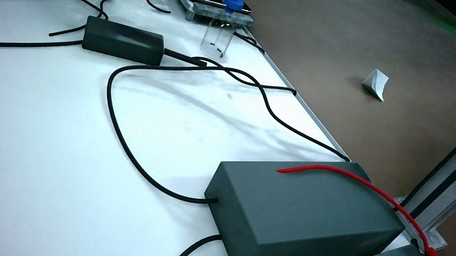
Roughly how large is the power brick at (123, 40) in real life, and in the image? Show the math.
True size ≈ 10.9 cm
Endpoints: (84, 31), (164, 51)
Size in the image = sqrt((164 - 84)^2 + (51 - 31)^2) = 82 px
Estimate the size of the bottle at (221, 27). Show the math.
True size ≈ 8.1 cm
Endpoints: (209, 57), (228, 11)
Size in the image = sqrt((228 - 209)^2 + (57 - 11)^2) = 50 px
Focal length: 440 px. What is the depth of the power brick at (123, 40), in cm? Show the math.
Depth = focal length * true size / size in the image = 440 * 10.9 / 82 = 58.5 cm
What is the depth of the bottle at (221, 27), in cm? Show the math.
Depth = focal length * true size / size in the image = 440 * 8.1 / 50 = 71.3 cm
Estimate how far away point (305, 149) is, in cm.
62.6
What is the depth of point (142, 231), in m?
0.417
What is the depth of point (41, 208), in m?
0.394
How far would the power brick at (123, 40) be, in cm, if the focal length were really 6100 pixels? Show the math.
Depth = focal length * true size / size in the image = 6100 * 10.9 / 82 = 810.9 cm
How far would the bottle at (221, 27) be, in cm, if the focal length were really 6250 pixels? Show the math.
Depth = focal length * true size / size in the image = 6250 * 8.1 / 50 = 1012.5 cm
